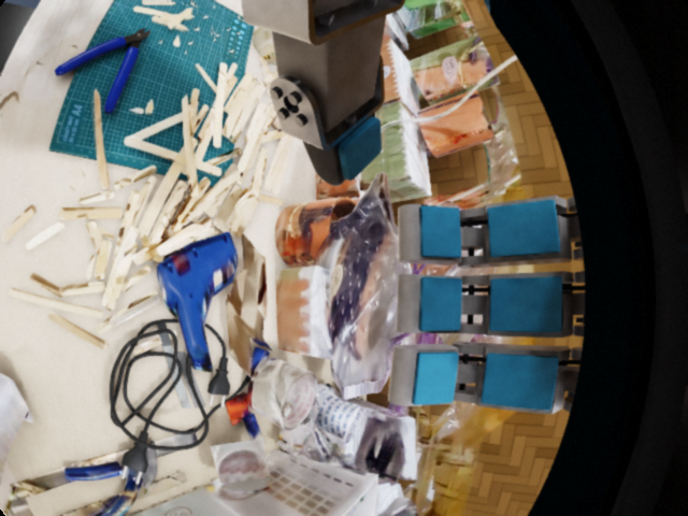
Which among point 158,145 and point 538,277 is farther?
point 158,145

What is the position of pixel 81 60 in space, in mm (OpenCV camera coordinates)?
(-271, -203, 164)

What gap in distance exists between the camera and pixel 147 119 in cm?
24.8

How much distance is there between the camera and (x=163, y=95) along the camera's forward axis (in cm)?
26.0

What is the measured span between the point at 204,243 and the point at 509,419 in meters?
0.542

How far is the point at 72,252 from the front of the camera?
0.190m

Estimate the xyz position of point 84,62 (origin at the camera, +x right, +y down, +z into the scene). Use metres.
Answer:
(-0.270, -0.203, 0.169)

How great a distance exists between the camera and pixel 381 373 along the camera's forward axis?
356mm

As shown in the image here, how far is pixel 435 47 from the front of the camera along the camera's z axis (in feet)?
1.552

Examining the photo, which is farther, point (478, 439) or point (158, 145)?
point (478, 439)

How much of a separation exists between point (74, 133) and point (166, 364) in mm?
260

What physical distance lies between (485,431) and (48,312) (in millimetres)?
642

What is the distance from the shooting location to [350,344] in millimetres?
345

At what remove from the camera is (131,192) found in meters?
0.237

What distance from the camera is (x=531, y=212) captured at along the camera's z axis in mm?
103

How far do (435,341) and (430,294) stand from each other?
0.334 m

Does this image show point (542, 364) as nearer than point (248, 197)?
Yes
